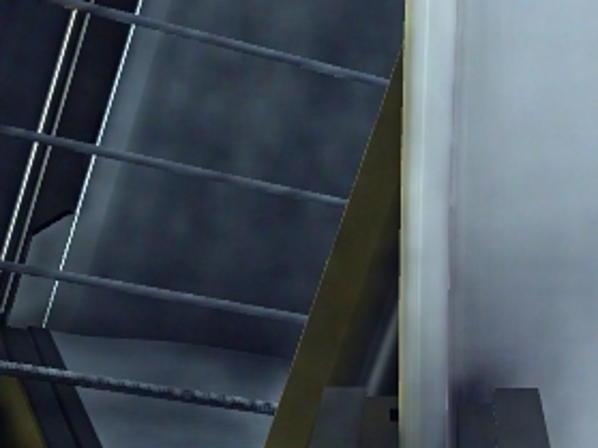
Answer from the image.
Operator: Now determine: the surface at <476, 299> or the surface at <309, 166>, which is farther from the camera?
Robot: surface at <309, 166>
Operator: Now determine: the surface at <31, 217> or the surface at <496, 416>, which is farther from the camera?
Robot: surface at <31, 217>
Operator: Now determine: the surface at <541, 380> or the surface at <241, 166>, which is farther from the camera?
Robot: surface at <241, 166>
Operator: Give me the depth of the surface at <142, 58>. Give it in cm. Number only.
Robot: 32.2
